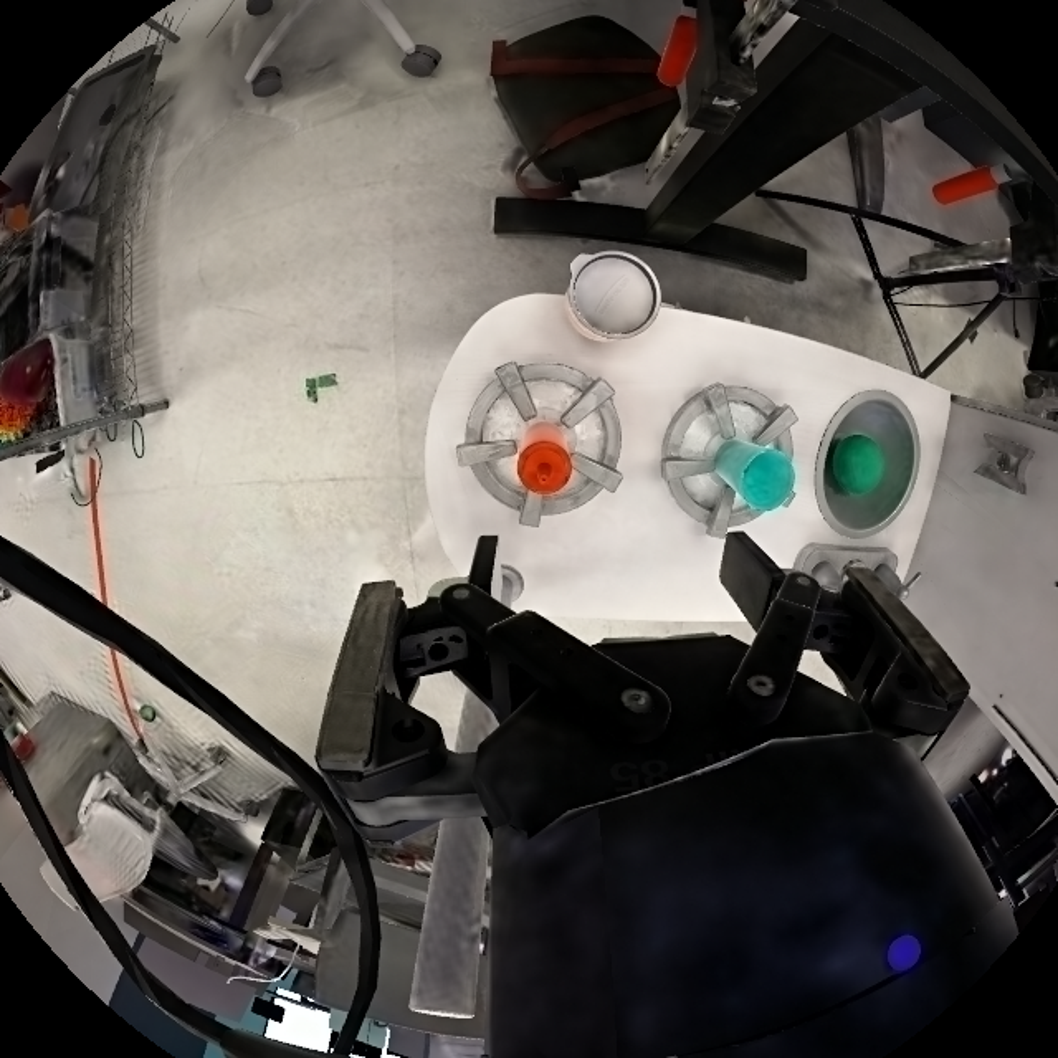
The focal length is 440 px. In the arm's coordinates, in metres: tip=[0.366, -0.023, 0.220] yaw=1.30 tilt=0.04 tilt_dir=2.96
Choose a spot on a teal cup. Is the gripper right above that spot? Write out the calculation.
Teal cup: at (764, 486)
Going straight down, the gripper lands at: (570, 443)
Offset right in the picture ~ 0.163 m
Offset up in the picture ~ -0.023 m
Picture right, in the arm's axes = (cos(yaw), sin(yaw)) = (cos(1.30), sin(1.30)) = (0.267, 0.964)
Picture up, in the arm's axes = (-sin(yaw), cos(yaw)) = (-0.964, 0.267)
Move = offset right * picture right + offset up * picture up = 0.163 * (0.267, 0.964) + (-0.023) * (-0.964, 0.267) = (0.066, 0.151) m
Target = tip + move = (0.366, -0.023) + (0.066, 0.151) = (0.432, 0.128) m
Distance to move = sqrt(0.066**2 + 0.151**2) = 0.165 m
Lined up (within 0.02 m)? 0.165 >= 0.02, so no
